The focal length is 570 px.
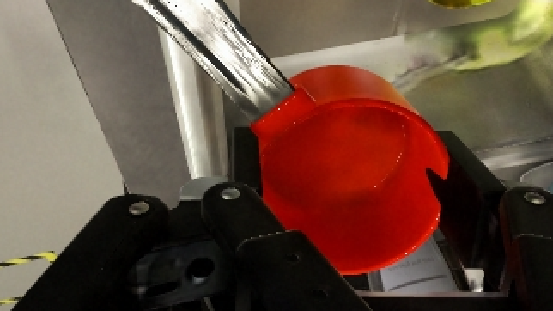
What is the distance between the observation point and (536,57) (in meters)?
0.618

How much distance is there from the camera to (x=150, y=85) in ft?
1.220

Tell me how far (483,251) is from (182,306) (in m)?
0.658

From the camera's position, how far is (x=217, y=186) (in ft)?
0.399

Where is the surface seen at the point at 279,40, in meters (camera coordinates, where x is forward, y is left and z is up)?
(0.559, -0.002, 0.113)

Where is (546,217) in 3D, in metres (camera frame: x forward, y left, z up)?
(0.119, -0.053, -0.012)

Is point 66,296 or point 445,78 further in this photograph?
point 445,78

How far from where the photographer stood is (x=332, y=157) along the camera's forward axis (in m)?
0.184

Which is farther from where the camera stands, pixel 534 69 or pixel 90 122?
pixel 90 122

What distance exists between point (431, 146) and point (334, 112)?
0.109 feet

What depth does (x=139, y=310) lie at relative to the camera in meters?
0.116

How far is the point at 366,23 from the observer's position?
0.569 m

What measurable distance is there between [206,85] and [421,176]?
0.772ft

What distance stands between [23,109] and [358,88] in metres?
1.695

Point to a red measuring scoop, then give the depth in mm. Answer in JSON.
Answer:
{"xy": [340, 128], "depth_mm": 179}

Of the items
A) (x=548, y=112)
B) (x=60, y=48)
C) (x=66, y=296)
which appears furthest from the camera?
(x=60, y=48)

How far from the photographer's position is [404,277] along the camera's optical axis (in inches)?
24.59

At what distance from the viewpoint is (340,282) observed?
0.290 feet
